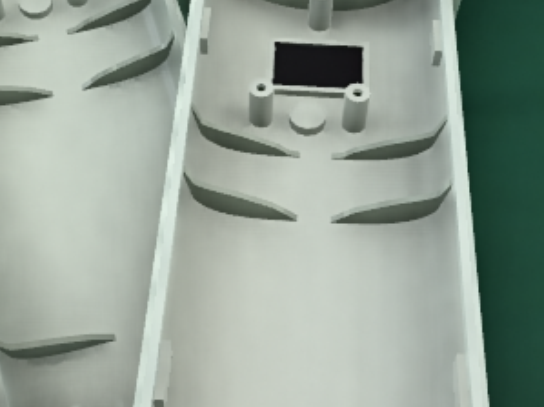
Operator: What depth does the camera see the surface at (91, 324) at?
Robot: 15.9 cm
Operator: Need the farther of the surface at (453, 260) and the surface at (526, 35) from the camera.
Robot: The surface at (526, 35)
Operator: how far away is the surface at (170, 55) from the camera in this shot
Robot: 17.6 cm
Operator: distance from camera to the surface at (406, 353)?
Robot: 13.8 cm
Operator: Report the depth value at the surface at (151, 93).
Robot: 17.7 cm
Operator: How far into the scene is the surface at (499, 206), counting from the camera?
Robot: 18.1 cm
